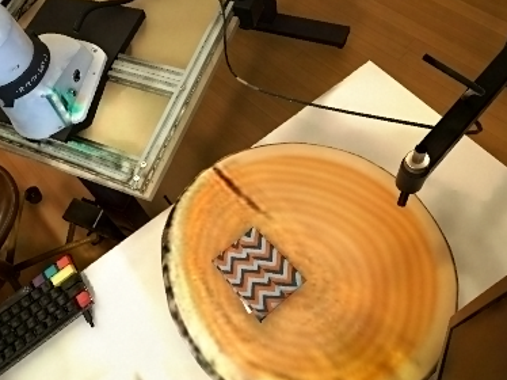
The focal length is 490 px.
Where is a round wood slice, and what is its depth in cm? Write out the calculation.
Pixel: (382, 325)
Opposite edges: (186, 343), (434, 218)
Apparent size = √((434 − 186)² + (343 − 218)²) = 278 px
True size ≈ 37.3 cm
Distance from the camera = focal length × true size ÷ apparent size = 490 × 37.3 ÷ 278 = 65.7 cm
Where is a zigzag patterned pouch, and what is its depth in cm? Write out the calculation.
Pixel: (267, 289)
Opposite edges: (231, 245), (281, 301)
Apparent size = √((281 − 231)² + (301 − 245)²) = 75 px
True size ≈ 9.7 cm
Distance from the camera = focal length × true size ÷ apparent size = 490 × 9.7 ÷ 75 = 63.4 cm
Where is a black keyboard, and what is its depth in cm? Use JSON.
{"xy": [48, 289], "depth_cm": 77.9}
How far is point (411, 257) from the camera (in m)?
0.64
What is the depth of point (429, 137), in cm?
40.0
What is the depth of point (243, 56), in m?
1.88
